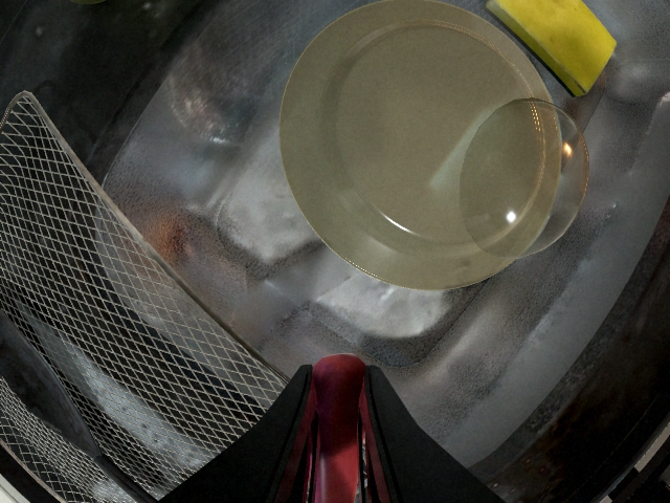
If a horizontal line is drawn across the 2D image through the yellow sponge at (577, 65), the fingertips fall below it.
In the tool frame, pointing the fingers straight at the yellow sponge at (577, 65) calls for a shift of 0.203 m right and 0.134 m up.
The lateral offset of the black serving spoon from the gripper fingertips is 0.186 m left.
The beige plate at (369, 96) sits 0.201 m from the camera.
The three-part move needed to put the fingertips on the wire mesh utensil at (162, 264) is 0.063 m left, 0.025 m up and 0.027 m forward.
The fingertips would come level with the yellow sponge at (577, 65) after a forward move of 0.185 m.
